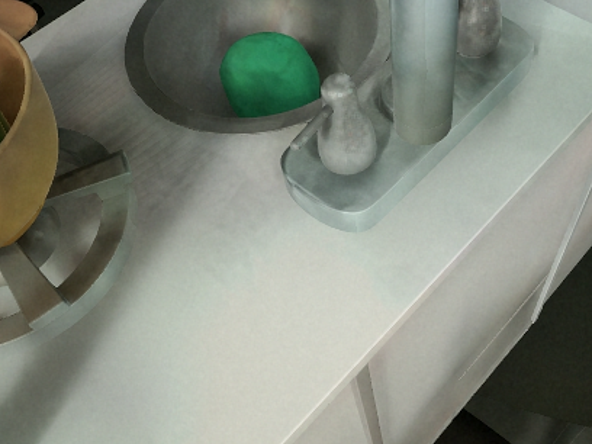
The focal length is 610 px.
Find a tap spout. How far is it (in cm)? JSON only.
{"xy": [431, 34], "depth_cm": 16.7}
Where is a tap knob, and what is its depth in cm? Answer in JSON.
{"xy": [351, 128], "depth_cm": 26.4}
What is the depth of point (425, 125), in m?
0.19
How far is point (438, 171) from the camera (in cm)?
30.7
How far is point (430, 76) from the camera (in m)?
0.18
